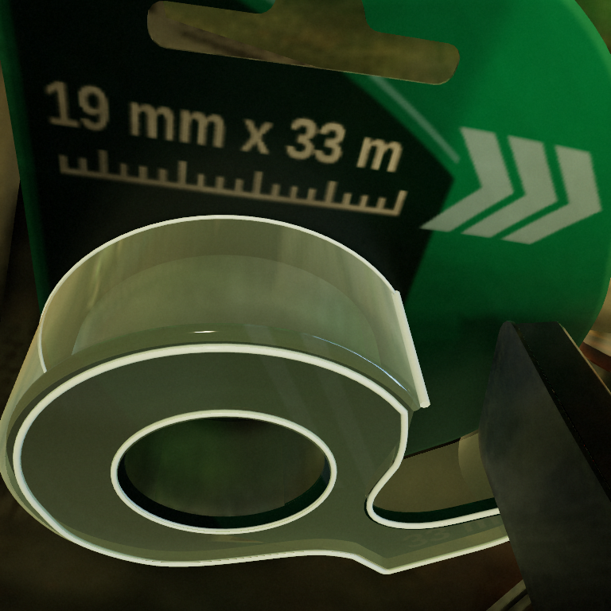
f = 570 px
depth check: the spot at pixel <78, 581> beyond the spot at pixel <5, 63>?
yes
Give the depth of the spot at pixel <403, 588> relative to the camera. Round it.
The range from the camera to the spot at pixel <403, 588> is 5 inches.
Say whether the spot at pixel <184, 89> sits closer to the lens than the spot at pixel <450, 369> does.
yes
Between the spot at pixel <184, 89> and the spot at pixel <323, 50>, how far is it? Round it.
The spot at pixel <323, 50> and the spot at pixel <184, 89> are 2 inches apart.
what is distance between the spot at pixel <450, 369> and the spot at pixel <5, 63>
Round it.
The straight-line distance between the spot at pixel <450, 369> and the spot at pixel <5, 63> is 3 inches.
How far is the spot at pixel <78, 581> located from the spot at pixel <327, 477>? Round it.
Between the spot at pixel <78, 581> and the spot at pixel <327, 477>, the distance is 2 inches.
How far does the spot at pixel <323, 50> lie from the point of view of this shot? Round it.
The range from the camera to the spot at pixel <323, 50> is 4 inches.
